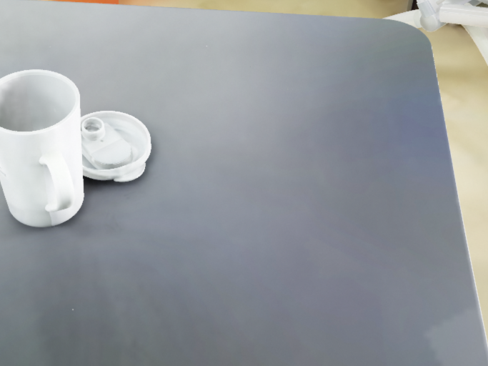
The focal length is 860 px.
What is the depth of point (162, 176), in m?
0.836
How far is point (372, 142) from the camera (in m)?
0.862
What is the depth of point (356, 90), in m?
0.923
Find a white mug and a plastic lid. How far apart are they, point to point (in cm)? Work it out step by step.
White mug: at (26, 144), depth ≈ 70.9 cm
Plastic lid: at (116, 159), depth ≈ 84.1 cm
Offset across the image ≈ 7.4 cm
Depth offset = 84.1 - 70.9 = 13.2 cm
Straight-line distance = √(offset across the image² + depth offset²) = √(7.4² + 13.2²) = 15.1 cm
